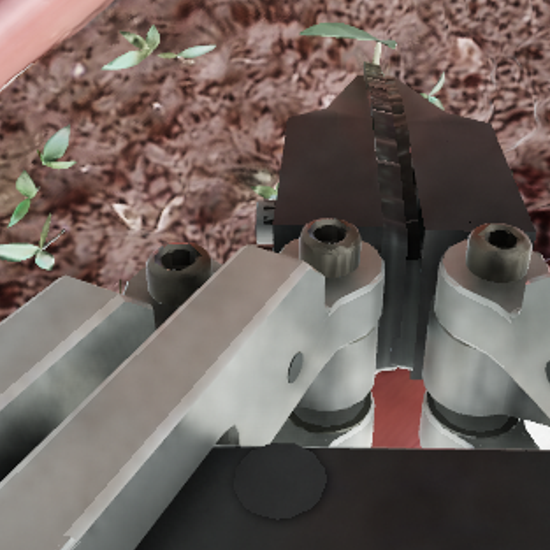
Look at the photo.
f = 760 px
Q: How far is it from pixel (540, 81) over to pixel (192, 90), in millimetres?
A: 127 millimeters
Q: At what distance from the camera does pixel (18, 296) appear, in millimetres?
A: 253 millimeters
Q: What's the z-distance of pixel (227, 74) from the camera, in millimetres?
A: 253 millimeters
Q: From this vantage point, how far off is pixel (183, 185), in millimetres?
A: 253 millimeters
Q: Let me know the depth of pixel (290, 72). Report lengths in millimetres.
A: 249 millimeters
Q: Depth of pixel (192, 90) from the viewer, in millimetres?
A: 249 millimeters
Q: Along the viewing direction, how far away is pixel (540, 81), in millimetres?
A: 269 millimeters
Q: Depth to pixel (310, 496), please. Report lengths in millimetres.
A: 47 millimeters
